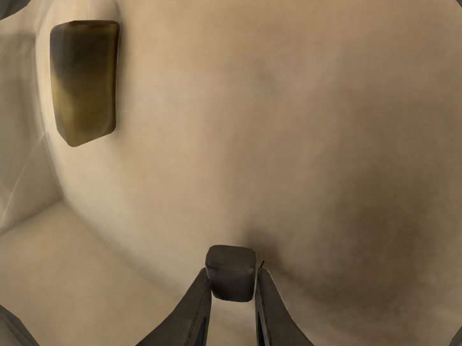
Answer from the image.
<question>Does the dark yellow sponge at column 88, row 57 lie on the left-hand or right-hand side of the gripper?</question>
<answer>I'm going with left.</answer>
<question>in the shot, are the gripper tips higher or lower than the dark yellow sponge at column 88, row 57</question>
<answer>In the shot, the gripper tips appear lower than the dark yellow sponge at column 88, row 57.</answer>
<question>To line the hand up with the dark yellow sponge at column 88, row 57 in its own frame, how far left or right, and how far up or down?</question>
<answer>Go 82 mm to the left and 102 mm up.</answer>
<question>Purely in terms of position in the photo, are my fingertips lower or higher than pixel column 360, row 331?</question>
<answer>The fingertips are higher in the photo.</answer>
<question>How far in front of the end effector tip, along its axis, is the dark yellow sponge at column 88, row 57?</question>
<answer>Something like 44 mm.</answer>
